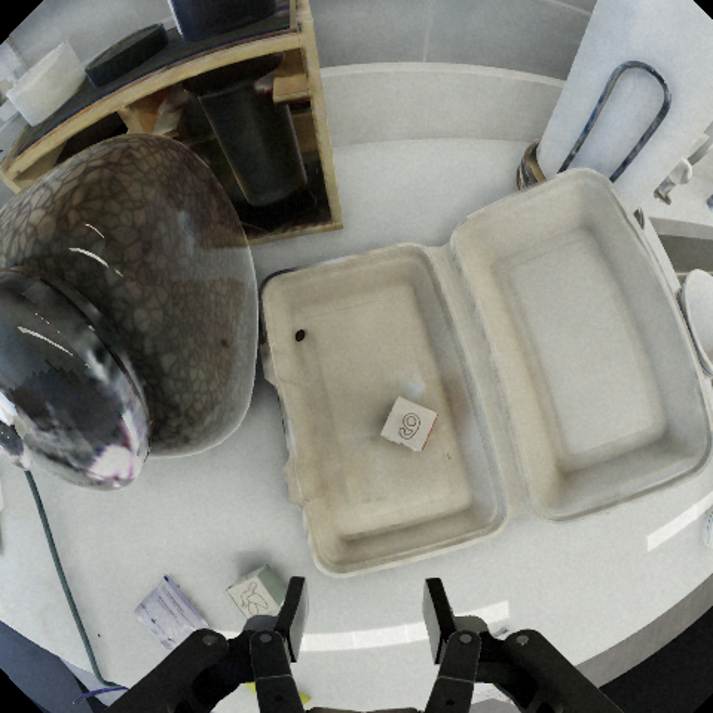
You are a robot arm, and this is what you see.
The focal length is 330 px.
Question: Is the small cube block located at <410, 416> less than 80 millimetres from the gripper's fingertips?
Answer: No.

Question: What's the left-right separation from the fingertips to the takeaway food container located at <559, 274>?
Answer: Right 163 millimetres.

Question: Robot: what's my move to the point at <410, 389> in my own frame, on all axes?
Answer: Right 34 millimetres, up 81 millimetres, forward 128 millimetres.

Question: Tell me the sideways distance I'd have to cover to line up with the point at <553, 287>.
Answer: Right 157 millimetres.

Question: If the gripper were to line up with the point at <510, 204>, would it shift left or right?
Answer: Right.

Question: What's the camera's distance to the takeaway food container located at <559, 274>?
Answer: 244 millimetres.

Question: The point at <510, 204>: how far in front of the fingers, along the direction the hand points?
Answer: 106 millimetres.

